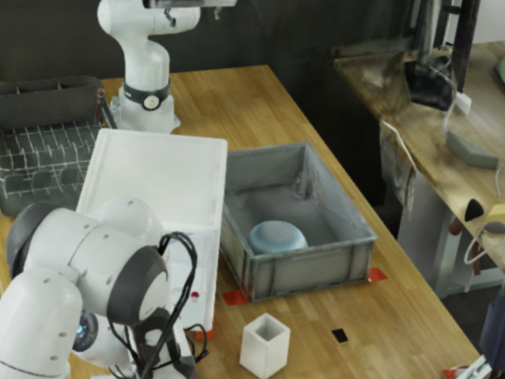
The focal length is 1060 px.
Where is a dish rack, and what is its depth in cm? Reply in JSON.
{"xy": [45, 180], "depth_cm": 240.8}
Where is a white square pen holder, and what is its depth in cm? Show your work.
Location: (273, 337)
Endpoints: (261, 378), (268, 314)
Span in pixels = sqrt((268 - 261)**2 + (378 - 314)**2) = 64 px
True span ~ 12.5 cm
Distance = focal length * true span / span in pixels = 1060 * 12.5 / 64 = 207.0 cm
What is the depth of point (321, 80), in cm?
340.8
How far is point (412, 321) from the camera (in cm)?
227.3
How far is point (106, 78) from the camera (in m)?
3.08
